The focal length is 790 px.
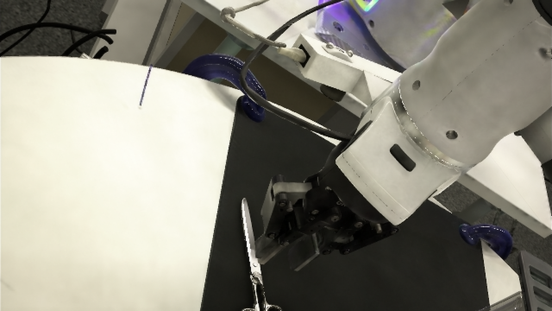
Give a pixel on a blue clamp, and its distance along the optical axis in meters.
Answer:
(500, 245), 1.017 meters

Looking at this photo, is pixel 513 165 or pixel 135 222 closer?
pixel 135 222

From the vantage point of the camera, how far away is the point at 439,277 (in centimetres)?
90.5

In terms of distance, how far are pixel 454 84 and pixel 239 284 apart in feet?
0.958

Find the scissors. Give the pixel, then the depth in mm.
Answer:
[254, 268], 734 mm

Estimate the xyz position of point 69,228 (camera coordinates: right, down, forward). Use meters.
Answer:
(-0.169, 0.059, 0.646)

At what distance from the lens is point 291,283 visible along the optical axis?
0.758 metres

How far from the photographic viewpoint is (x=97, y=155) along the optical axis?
2.327 feet

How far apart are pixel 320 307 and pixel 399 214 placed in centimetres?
24.6

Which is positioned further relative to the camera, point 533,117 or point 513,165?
point 513,165

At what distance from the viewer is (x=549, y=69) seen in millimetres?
501

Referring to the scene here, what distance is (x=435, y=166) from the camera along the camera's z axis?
22.15 inches

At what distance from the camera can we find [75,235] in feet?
2.119

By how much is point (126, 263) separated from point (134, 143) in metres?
0.131

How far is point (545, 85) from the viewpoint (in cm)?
51.0

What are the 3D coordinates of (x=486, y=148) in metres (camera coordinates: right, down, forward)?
(0.149, -0.005, 0.563)

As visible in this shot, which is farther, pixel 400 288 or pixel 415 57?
pixel 415 57

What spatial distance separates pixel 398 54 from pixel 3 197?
579 millimetres

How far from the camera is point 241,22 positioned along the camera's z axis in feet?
3.016
